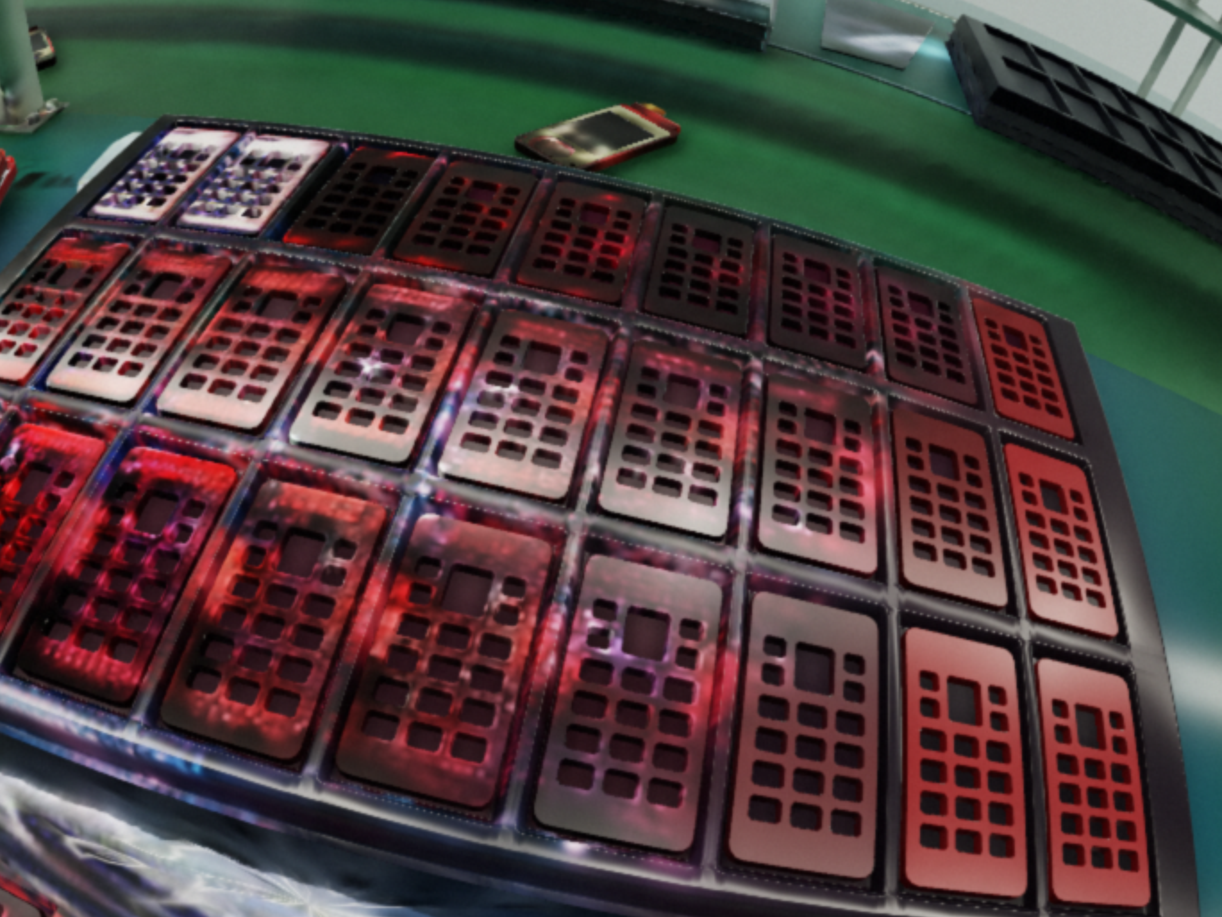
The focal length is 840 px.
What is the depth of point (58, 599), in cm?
25.5
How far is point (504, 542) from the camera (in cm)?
30.3
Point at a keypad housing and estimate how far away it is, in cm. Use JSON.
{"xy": [468, 794], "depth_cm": 25.0}
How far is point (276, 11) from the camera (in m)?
0.586
